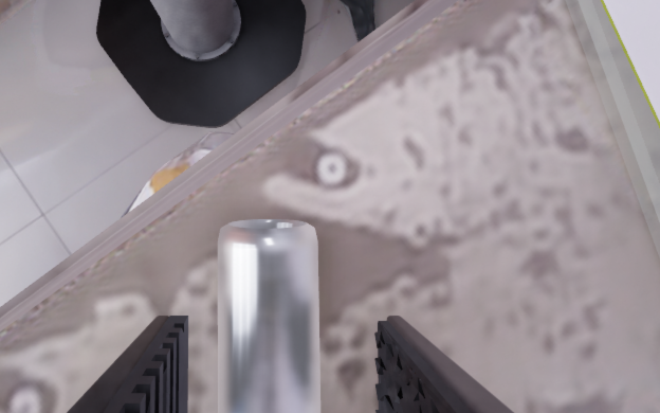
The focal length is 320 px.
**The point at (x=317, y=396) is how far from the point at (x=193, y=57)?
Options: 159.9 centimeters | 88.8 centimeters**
88.8 centimeters

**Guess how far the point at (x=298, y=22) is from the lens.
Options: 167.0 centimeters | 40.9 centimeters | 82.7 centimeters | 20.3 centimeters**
82.7 centimeters

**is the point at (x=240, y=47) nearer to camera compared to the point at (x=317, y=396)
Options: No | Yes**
No

